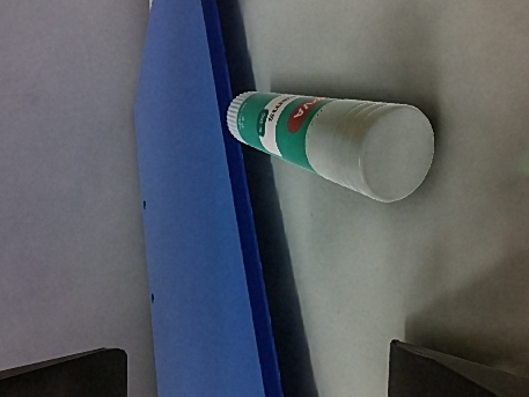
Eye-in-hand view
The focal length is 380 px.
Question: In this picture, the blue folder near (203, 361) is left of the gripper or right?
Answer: left

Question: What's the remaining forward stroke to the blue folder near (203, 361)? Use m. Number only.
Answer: 0.093

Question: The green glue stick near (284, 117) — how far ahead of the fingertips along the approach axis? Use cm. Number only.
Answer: 2.3

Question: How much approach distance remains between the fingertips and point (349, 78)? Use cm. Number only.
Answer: 3.1

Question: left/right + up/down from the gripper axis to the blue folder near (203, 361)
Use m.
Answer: 0.034 left and 0.051 down

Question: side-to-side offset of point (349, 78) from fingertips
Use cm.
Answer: 2.4 right

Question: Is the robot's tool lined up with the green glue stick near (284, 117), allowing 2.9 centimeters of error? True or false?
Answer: false

